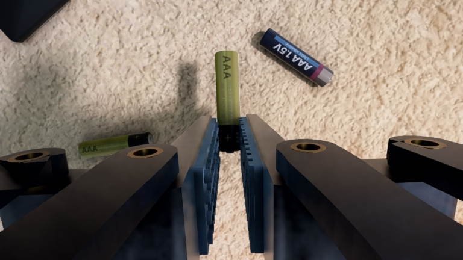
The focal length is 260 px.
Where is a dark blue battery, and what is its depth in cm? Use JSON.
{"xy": [311, 71], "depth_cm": 13.9}
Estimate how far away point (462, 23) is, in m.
0.14
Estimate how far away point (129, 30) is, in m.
0.15
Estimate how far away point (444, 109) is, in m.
0.15
